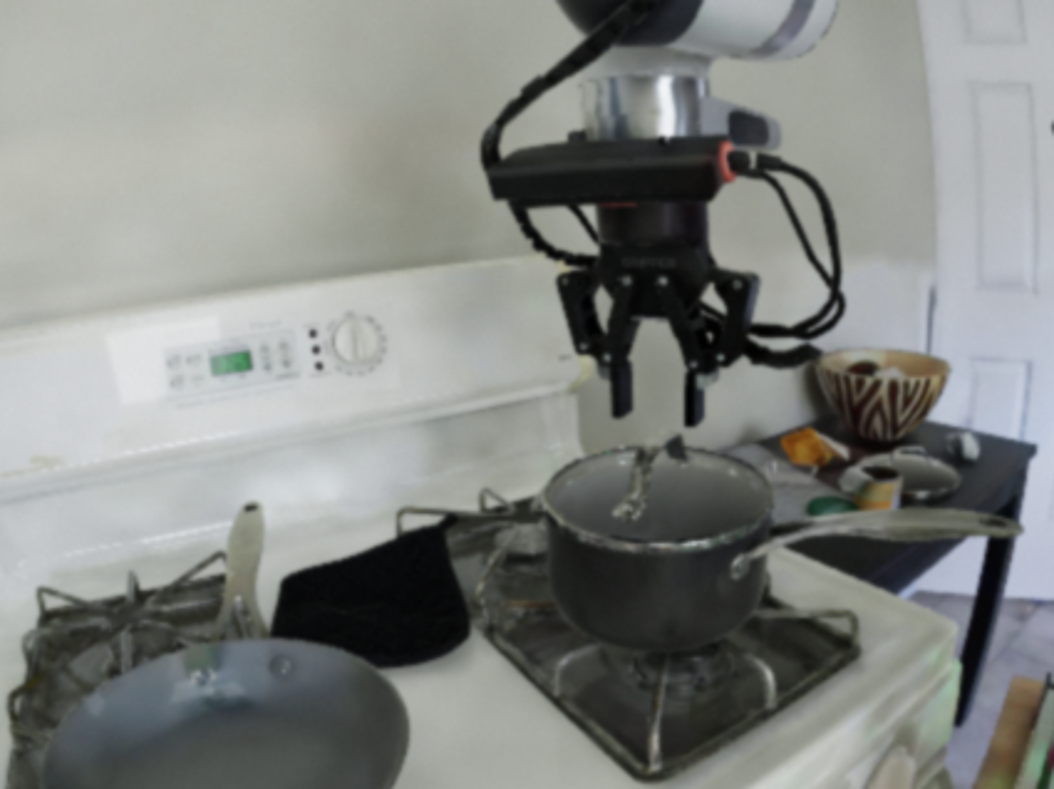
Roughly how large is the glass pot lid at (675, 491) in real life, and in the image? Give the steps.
Real size ≈ 16.8 cm
Opposite edges: (543, 491), (773, 491)
Size in pixels = 773 − 543 = 230 px
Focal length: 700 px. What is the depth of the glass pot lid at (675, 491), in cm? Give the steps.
Depth = focal length × real size / size in pixels = 700 × 16.8 / 230 = 51.1 cm
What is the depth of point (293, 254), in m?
0.93
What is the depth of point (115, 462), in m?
0.62
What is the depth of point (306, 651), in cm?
41.0
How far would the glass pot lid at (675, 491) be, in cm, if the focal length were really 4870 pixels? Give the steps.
Depth = focal length × real size / size in pixels = 4870 × 16.8 / 230 = 355.7 cm
